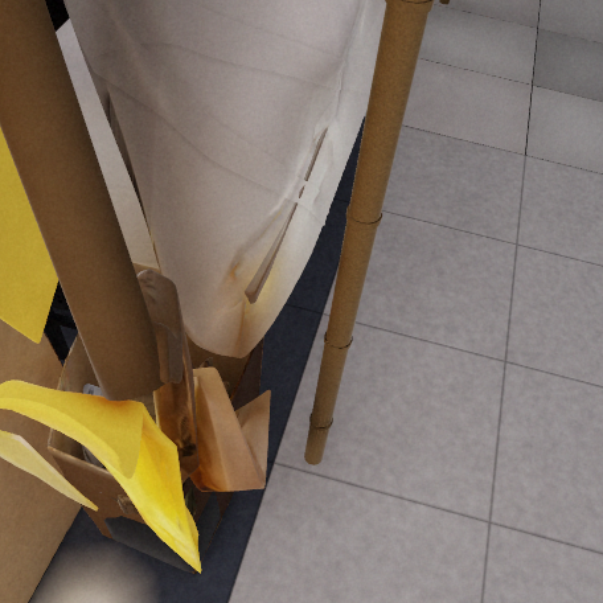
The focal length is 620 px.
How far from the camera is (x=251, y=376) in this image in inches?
53.09

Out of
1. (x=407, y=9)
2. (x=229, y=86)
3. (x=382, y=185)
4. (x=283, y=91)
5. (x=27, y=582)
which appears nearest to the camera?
(x=407, y=9)

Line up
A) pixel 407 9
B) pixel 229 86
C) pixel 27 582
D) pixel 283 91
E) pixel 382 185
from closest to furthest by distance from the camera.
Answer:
1. pixel 407 9
2. pixel 382 185
3. pixel 229 86
4. pixel 283 91
5. pixel 27 582

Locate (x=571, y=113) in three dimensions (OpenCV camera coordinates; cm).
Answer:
(121.7, -83.6, 288.2)

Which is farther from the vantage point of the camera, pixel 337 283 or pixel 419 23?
pixel 337 283

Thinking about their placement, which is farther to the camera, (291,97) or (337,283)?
(291,97)

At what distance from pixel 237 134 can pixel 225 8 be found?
0.187 metres

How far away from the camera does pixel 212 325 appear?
1082 millimetres

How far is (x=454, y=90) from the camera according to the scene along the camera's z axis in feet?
9.560

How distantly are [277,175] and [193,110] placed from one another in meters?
0.301

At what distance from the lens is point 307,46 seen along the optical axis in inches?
50.99

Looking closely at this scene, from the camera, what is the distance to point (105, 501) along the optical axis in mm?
1242

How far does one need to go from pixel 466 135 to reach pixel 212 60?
1.892m

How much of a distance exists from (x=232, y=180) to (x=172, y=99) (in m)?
0.225

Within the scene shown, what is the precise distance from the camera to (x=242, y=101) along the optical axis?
3.709ft

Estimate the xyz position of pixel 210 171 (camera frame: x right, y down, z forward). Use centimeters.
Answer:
(-14.7, -20.9, 105.8)

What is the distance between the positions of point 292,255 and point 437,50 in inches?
87.31

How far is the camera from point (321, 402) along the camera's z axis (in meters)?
1.413

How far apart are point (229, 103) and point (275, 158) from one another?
0.577 feet

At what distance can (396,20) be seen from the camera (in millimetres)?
768

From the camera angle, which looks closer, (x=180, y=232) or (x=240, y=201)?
(x=180, y=232)

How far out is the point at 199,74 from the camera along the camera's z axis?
0.995 metres

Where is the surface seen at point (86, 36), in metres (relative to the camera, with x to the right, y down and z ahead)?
(-0.209, -0.256, 0.651)
